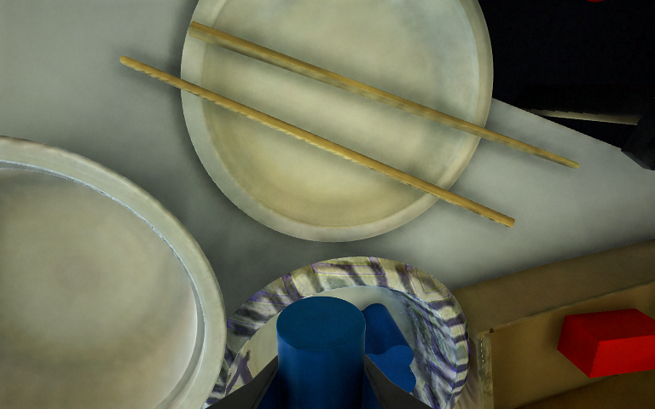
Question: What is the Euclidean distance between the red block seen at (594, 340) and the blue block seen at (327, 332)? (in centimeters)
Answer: 21.7 centimeters.

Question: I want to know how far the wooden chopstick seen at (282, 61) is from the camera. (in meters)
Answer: 0.161 meters.

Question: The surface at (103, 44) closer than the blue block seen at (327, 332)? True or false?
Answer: False.

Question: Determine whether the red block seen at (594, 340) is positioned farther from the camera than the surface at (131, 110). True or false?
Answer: True.

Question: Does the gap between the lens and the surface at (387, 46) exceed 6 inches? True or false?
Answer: True.

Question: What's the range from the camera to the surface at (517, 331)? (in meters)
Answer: 0.259 meters.

